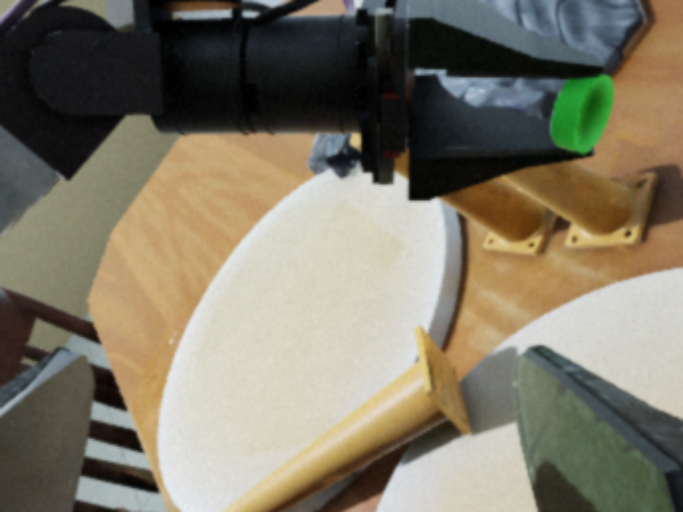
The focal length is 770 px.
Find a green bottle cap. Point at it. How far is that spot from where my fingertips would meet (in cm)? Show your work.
Where the fingertips would meet: at (298, 344), depth ≈ 14.4 cm
Green bottle cap: at (572, 133), depth ≈ 31.6 cm
Ahead = object depth - fingertip depth = 31.6 - 14.4 = 17.2 cm
Right of the fingertips ≈ 11.0 cm
Down from the fingertips ≈ -6.9 cm
Total distance = √(ahead² + right² + down²) = √(17.2² + 11.0² + (-6.9)²) = 21.6 cm
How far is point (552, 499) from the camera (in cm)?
13.0
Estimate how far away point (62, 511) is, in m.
0.13
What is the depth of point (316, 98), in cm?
35.9
